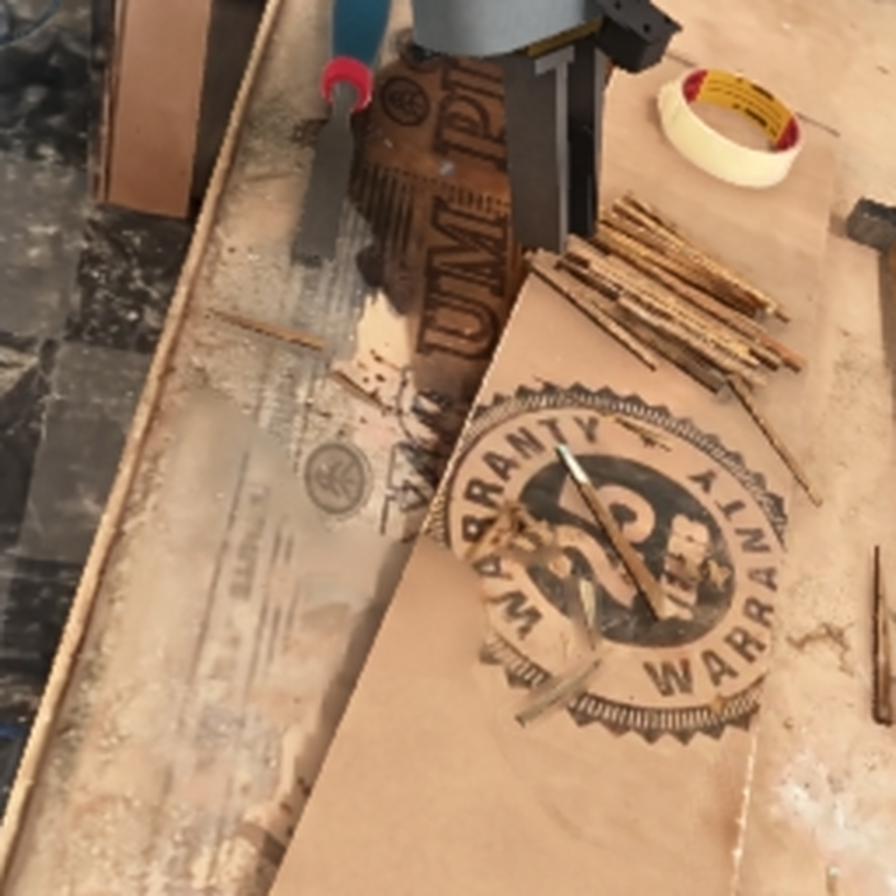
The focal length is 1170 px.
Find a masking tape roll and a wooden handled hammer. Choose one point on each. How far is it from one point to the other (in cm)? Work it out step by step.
Masking tape roll: pixel (785, 141), depth ≈ 74.7 cm
Wooden handled hammer: pixel (894, 239), depth ≈ 75.0 cm
Offset in the image plane ≈ 9.3 cm
Depth offset = 75.0 − 74.7 = 0.3 cm
Straight-line distance = √(offset in the image plane² + depth offset²) = √(9.3² + 0.3²) = 9.3 cm
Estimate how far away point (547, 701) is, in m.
0.450
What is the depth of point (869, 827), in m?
0.494
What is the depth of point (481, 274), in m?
0.614
